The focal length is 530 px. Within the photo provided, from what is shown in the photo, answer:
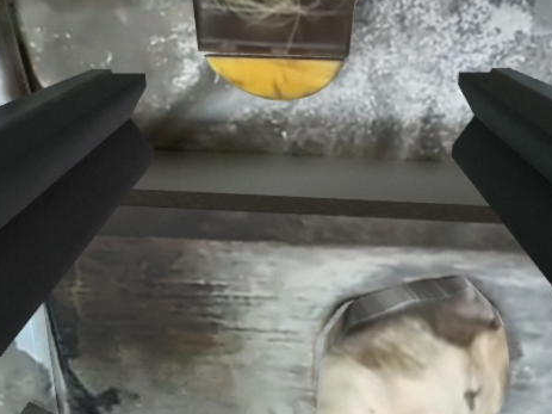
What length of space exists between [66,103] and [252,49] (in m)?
0.162

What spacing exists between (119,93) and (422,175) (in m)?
0.196

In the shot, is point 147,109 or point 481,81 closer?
point 481,81

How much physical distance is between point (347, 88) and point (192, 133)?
8.4 cm

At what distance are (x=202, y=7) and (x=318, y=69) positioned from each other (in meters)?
0.060

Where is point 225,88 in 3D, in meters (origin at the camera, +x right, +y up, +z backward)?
(-0.025, 0.060, -0.271)

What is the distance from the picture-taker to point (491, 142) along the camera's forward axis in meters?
0.104

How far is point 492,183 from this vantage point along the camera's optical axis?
0.317 feet

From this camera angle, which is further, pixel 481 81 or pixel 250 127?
pixel 250 127

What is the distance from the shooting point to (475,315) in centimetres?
15.9

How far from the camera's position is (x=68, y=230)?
0.278 feet

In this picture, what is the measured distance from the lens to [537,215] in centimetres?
8.0

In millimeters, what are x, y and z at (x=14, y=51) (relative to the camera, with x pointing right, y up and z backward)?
(-115, 70, -246)

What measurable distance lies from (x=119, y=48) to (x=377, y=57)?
129 mm

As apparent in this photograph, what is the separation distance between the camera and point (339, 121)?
0.871ft

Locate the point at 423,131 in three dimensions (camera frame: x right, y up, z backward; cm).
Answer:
(7.5, 3.8, -26.0)

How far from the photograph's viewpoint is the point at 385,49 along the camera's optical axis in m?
0.250

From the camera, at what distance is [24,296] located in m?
0.071

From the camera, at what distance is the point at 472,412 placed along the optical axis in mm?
155
